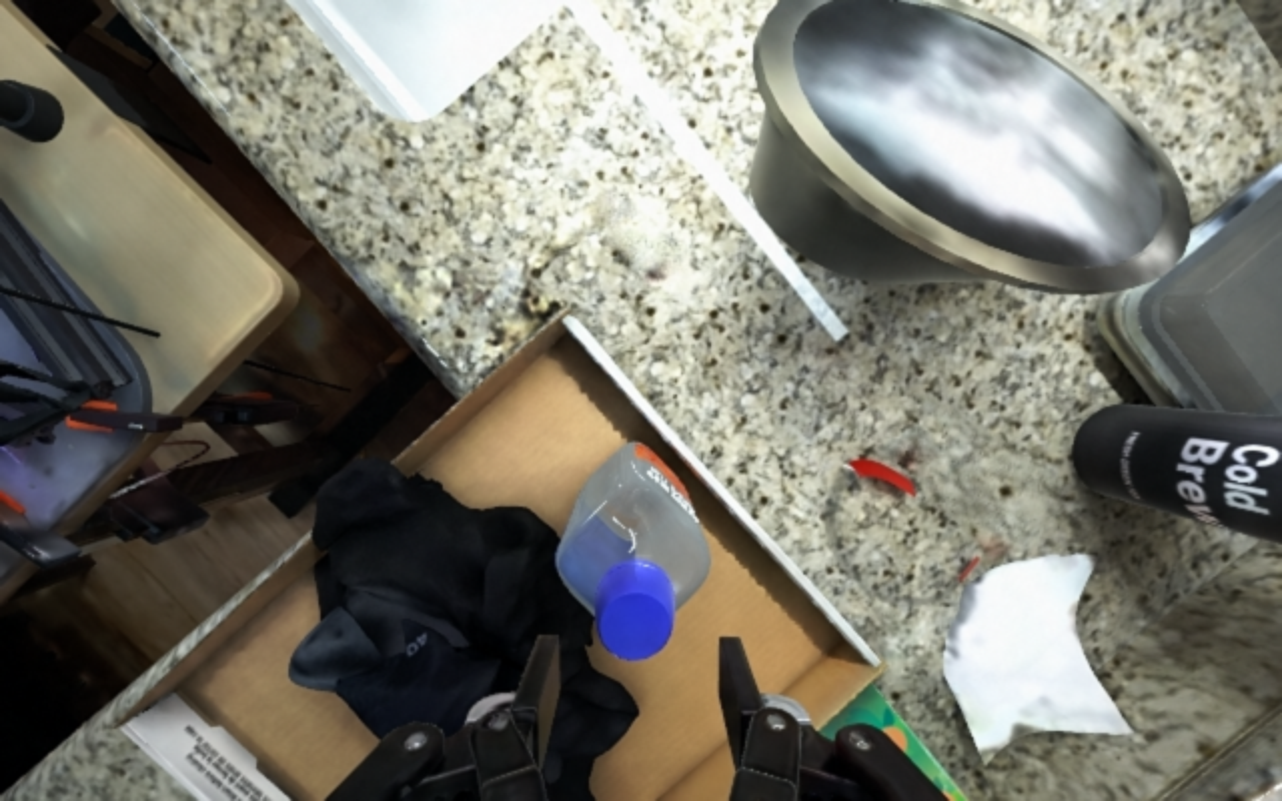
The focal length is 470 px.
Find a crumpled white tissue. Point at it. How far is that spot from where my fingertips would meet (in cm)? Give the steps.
Where the fingertips would meet: pixel (639, 658), depth ≈ 16.5 cm
Crumpled white tissue: pixel (1028, 611), depth ≈ 35.2 cm
Forward = object depth - fingertip depth = 35.2 - 16.5 = 18.7 cm
Right of the fingertips ≈ 29.1 cm
Down from the fingertips ≈ 6.7 cm
Straight-line distance = sqrt(forward^2 + right^2 + down^2) = sqrt(18.7^2 + 29.1^2 + 6.7^2) = 35.2 cm
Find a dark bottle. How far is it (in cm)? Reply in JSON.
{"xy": [1206, 459], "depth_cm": 27.1}
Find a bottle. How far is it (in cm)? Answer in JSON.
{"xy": [635, 521], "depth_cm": 20.0}
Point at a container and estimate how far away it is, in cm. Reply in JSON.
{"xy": [1114, 307], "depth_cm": 33.1}
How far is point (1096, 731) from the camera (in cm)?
33.7
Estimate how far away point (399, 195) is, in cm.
33.1
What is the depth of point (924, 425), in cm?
35.1
